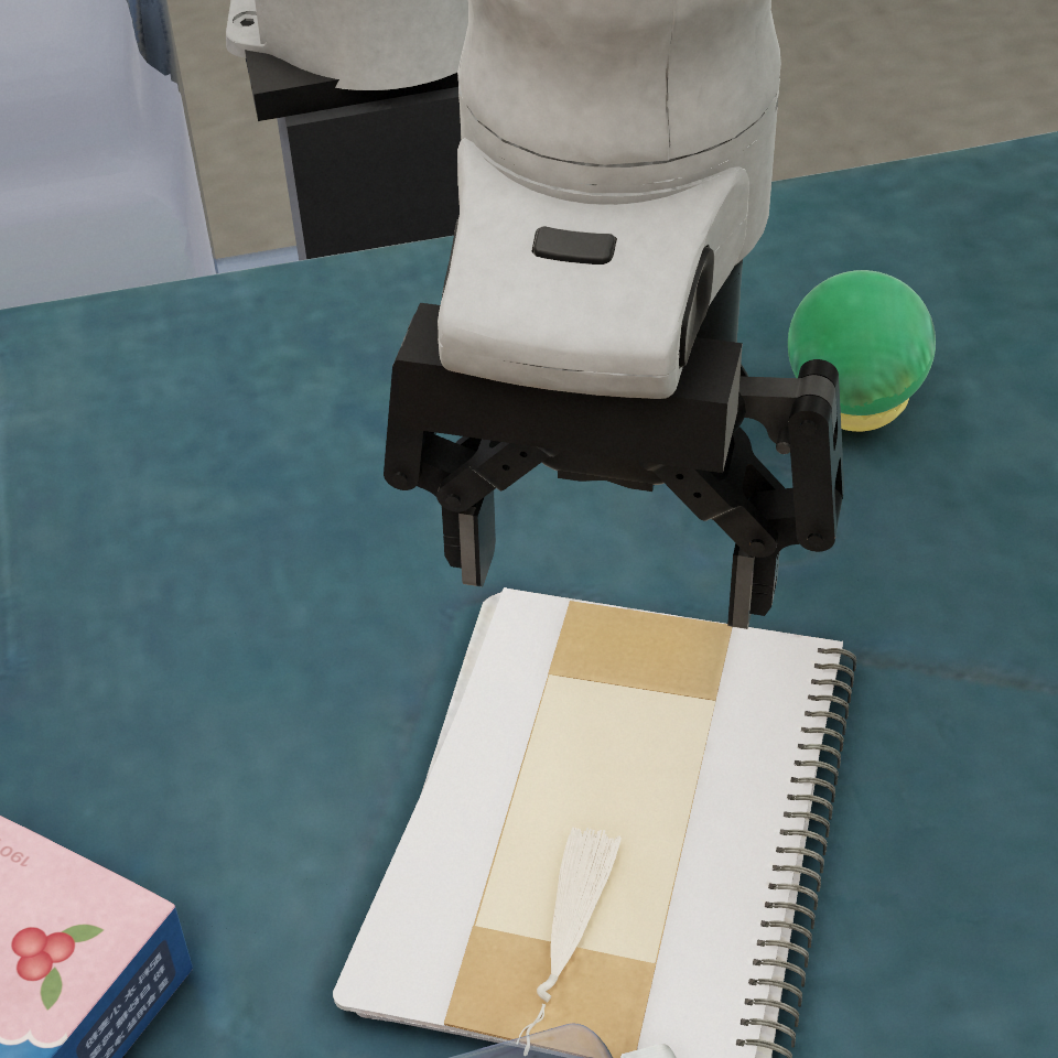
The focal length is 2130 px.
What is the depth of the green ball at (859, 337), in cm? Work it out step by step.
Actual span: about 6.4 cm
Edges: (805, 295), (921, 385)
Span in the image = sqrt((921 - 805)^2 + (385 - 295)^2) = 147 px
Depth = focal length * actual span / span in the image = 2130 * 6.4 / 147 = 92.7 cm
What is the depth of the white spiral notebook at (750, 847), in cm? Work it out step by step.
Actual span: about 5.3 cm
Edges: (685, 835), (824, 862)
Span in the image = sqrt((824 - 685)^2 + (862 - 835)^2) = 142 px
Depth = focal length * actual span / span in the image = 2130 * 5.3 / 142 = 79.5 cm
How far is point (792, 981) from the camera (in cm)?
78.3
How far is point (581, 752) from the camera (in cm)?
85.2
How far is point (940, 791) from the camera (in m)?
0.835
